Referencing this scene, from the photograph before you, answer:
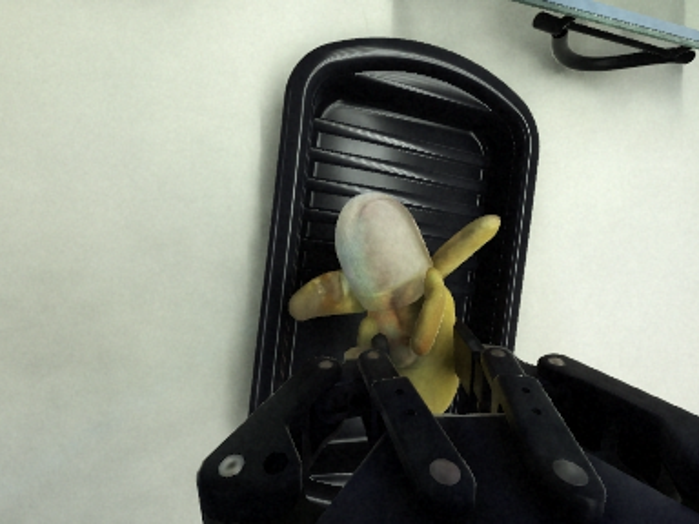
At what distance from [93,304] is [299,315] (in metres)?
0.106

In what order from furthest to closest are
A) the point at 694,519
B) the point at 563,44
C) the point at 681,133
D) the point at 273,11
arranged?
the point at 681,133 > the point at 563,44 > the point at 273,11 > the point at 694,519

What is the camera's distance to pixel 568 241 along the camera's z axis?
0.235 meters

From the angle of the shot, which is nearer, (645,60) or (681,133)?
(645,60)

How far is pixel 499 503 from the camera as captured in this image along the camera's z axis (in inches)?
2.51

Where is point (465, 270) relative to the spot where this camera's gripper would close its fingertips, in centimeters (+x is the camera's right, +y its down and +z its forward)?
(4.4, -3.3, 4.2)

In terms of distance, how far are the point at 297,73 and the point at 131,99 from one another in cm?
8.3

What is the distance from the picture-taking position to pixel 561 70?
22.5cm

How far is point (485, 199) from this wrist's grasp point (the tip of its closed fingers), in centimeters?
10.7

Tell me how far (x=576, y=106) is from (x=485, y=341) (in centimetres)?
18.7

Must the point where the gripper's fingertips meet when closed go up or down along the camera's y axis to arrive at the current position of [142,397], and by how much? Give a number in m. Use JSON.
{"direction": "down", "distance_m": 0.032}

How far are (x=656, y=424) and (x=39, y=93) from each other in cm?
26.2

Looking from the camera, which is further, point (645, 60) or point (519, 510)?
point (645, 60)

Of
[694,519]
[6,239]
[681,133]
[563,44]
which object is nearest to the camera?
[694,519]

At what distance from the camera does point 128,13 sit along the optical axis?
15.1cm

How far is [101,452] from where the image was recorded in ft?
0.518

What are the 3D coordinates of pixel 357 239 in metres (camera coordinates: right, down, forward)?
(0.003, -0.010, 0.132)

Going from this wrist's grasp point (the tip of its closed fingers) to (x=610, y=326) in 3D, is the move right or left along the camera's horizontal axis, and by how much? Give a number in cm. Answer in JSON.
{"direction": "right", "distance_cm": 17.8}

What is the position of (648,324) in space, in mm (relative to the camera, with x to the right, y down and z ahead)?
(255, 53, 265)

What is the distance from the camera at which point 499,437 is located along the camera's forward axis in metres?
0.081

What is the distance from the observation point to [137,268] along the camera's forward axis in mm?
158

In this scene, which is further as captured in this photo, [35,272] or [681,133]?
[681,133]

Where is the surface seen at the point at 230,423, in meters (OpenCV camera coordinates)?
(-0.067, 0.090, 0.175)

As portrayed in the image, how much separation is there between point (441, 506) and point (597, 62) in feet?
0.951

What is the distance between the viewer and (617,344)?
0.840 feet

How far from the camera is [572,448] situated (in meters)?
0.069

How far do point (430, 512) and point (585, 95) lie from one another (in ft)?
0.956
